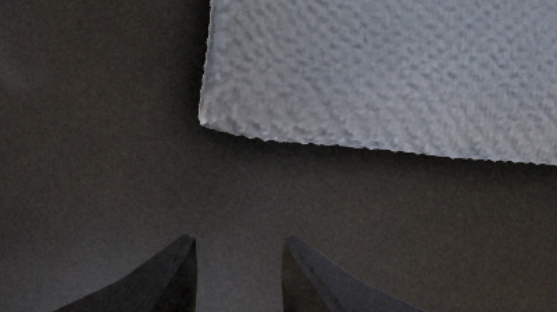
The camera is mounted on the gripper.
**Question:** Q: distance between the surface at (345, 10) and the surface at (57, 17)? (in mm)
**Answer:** 88 millimeters or so.

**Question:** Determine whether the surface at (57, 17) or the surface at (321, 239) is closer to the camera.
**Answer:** The surface at (57, 17), it seems.

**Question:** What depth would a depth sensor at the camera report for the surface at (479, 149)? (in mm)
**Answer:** It's roughly 204 millimeters from the lens.

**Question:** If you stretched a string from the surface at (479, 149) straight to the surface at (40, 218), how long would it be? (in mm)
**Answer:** 141 millimeters or so.

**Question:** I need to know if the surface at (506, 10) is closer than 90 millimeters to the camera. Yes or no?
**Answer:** No

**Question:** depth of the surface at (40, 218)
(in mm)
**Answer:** It's roughly 175 millimeters from the lens.

